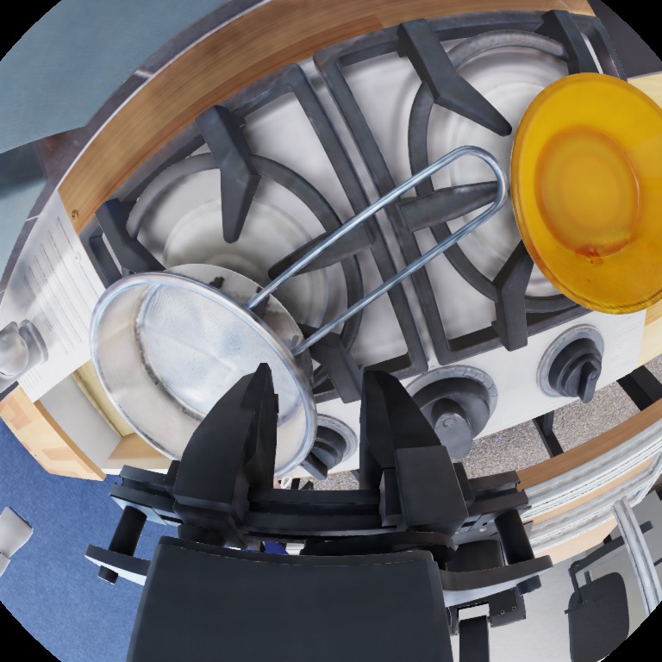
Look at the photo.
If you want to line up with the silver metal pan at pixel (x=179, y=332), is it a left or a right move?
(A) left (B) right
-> (A)
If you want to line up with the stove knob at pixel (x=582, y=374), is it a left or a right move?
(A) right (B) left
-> (A)
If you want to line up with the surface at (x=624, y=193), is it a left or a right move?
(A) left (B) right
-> (B)
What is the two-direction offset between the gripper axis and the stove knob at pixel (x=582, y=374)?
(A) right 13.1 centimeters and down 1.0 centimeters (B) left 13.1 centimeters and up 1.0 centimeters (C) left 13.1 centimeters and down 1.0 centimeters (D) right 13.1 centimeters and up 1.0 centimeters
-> (A)
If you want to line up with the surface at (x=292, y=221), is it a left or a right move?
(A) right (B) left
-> (B)
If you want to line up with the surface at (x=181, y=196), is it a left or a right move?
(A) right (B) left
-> (B)
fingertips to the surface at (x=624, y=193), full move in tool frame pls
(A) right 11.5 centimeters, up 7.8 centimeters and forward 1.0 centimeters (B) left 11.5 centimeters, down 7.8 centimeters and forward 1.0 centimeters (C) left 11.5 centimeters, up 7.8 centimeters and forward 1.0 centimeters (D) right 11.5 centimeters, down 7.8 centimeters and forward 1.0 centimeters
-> (A)
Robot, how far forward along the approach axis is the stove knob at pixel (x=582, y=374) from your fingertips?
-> 1.5 centimeters
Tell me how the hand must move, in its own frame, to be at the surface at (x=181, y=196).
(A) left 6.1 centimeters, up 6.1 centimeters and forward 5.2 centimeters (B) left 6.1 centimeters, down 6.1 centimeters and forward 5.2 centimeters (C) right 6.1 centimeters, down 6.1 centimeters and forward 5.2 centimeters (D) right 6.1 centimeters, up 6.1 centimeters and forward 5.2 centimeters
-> (A)
